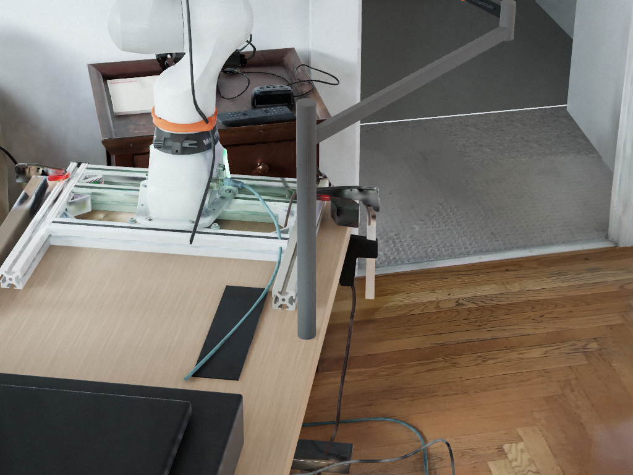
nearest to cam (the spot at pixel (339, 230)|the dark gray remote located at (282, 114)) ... the spot at pixel (339, 230)
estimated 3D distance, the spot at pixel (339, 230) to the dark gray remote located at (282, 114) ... 0.61 metres
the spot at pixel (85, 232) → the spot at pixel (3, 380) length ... 0.55 metres
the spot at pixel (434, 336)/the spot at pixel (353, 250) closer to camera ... the spot at pixel (353, 250)
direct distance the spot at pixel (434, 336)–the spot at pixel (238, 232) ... 1.19 metres
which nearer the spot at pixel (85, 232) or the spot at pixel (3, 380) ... the spot at pixel (3, 380)
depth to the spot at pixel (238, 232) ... 2.52 metres
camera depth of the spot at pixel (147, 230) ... 2.52 metres
